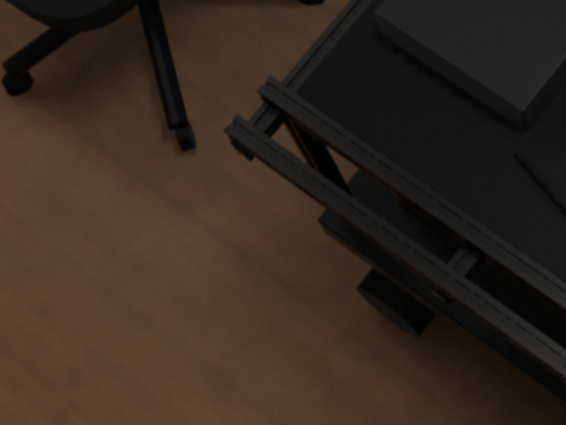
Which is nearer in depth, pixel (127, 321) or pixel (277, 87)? Between pixel (277, 87) and pixel (127, 321), the nearer to the camera turns out to be pixel (277, 87).
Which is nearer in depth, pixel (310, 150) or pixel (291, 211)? Between pixel (291, 211) and pixel (310, 150), the nearer to the camera turns out to be pixel (310, 150).
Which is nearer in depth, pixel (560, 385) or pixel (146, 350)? Between pixel (146, 350) and pixel (560, 385), the nearer to the camera turns out to be pixel (560, 385).
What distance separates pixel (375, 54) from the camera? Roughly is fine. From the lens, pixel (375, 54) is about 2.4m away.
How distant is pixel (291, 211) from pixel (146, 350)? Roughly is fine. The actual distance between pixel (146, 350) and pixel (291, 211) is close to 0.4m.
